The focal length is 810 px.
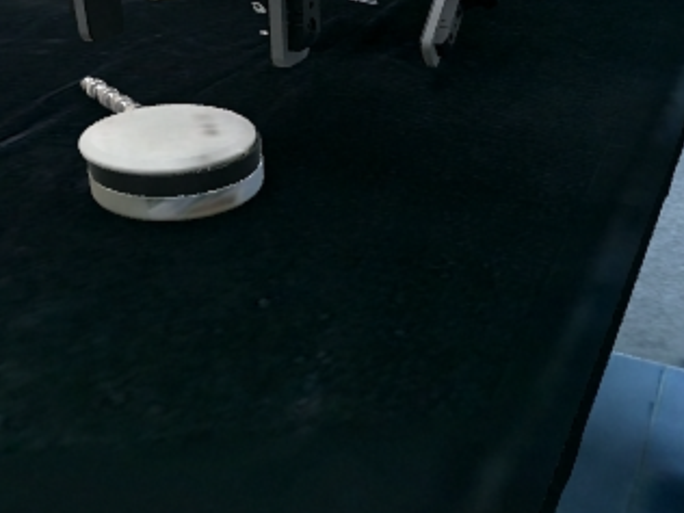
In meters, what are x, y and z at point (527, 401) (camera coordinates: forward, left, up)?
(0.231, -0.053, -0.041)

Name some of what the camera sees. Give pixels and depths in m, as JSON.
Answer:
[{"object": "white round tin cover", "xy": [174, 128], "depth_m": 0.344}]

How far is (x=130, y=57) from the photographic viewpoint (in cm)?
51.8

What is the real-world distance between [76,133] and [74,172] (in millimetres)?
48

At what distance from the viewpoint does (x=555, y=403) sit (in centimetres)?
23.1

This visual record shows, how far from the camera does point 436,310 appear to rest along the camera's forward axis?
27.1 centimetres

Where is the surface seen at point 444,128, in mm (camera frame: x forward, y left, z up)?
(414, -53, 65)

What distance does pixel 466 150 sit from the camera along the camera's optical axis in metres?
0.390

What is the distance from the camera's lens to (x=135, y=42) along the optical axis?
1.797ft

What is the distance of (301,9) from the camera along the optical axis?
0.302m

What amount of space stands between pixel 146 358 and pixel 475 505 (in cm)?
10.9

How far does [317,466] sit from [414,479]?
2.5cm

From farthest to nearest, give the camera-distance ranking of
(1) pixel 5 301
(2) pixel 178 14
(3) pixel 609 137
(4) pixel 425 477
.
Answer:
(2) pixel 178 14
(3) pixel 609 137
(1) pixel 5 301
(4) pixel 425 477

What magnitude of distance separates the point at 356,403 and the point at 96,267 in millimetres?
119

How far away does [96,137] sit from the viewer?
0.337 m

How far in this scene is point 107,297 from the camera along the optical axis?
277 millimetres

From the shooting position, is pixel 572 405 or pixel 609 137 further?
pixel 609 137

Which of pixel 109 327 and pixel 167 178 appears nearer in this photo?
pixel 109 327
